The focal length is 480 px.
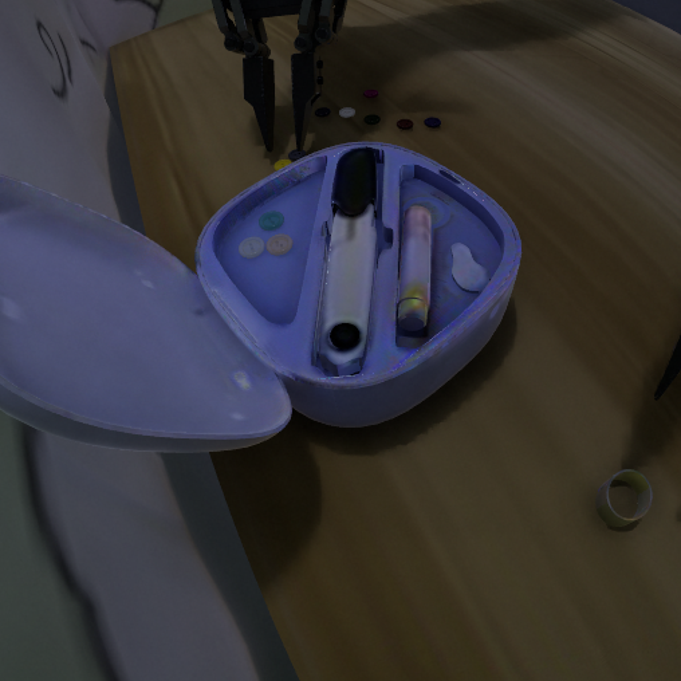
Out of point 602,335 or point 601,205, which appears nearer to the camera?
point 602,335

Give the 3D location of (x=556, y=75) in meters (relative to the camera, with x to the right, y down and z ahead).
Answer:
(0.181, -0.211, 0.323)

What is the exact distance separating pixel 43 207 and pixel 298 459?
136mm

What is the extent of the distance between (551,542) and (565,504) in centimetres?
1.5

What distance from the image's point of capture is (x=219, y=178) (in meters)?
0.283

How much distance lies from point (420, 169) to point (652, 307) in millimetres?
132

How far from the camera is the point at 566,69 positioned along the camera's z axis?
0.330 m

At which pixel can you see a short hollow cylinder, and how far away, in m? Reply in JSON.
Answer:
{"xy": [646, 498], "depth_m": 0.148}

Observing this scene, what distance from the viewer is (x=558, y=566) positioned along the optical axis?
0.485ft

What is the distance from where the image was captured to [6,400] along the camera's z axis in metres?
0.068

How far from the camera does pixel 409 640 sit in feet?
0.463

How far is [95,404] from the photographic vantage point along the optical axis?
10.0 centimetres

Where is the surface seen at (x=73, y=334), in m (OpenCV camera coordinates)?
(-0.073, -0.001, 0.117)

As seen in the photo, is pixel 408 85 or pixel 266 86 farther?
pixel 408 85

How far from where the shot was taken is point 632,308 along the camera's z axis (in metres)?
0.201

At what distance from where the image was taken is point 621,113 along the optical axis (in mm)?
289

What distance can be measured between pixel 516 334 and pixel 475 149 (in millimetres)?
137

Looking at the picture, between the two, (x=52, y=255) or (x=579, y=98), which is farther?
(x=579, y=98)
